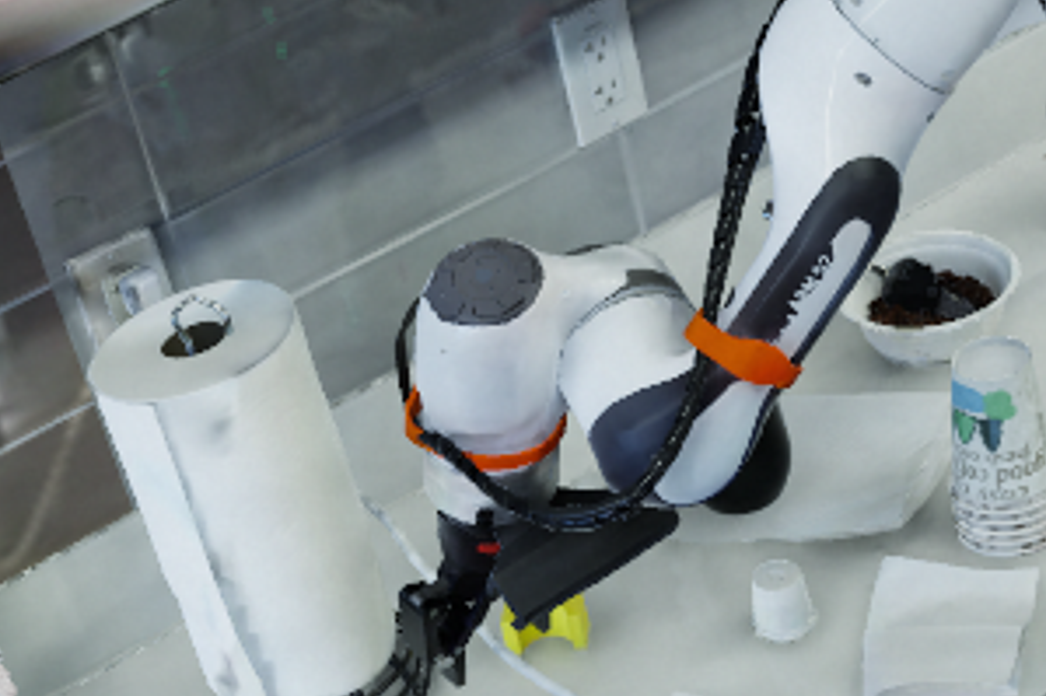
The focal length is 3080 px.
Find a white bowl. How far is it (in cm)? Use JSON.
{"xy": [921, 348], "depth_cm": 253.9}
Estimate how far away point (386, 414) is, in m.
2.492
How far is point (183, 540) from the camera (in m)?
2.163
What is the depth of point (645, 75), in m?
2.522
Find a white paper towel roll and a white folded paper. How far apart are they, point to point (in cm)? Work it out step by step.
White paper towel roll: pixel (236, 508), depth ≈ 214.5 cm
White folded paper: pixel (974, 659), depth ≈ 222.8 cm
Difference in the image plane ≈ 52.6 cm
Depth difference = 222.8 - 214.5 = 8.3 cm
Straight-line distance = sqrt(difference in the image plane^2 + depth difference^2) = sqrt(52.6^2 + 8.3^2) = 53.3 cm
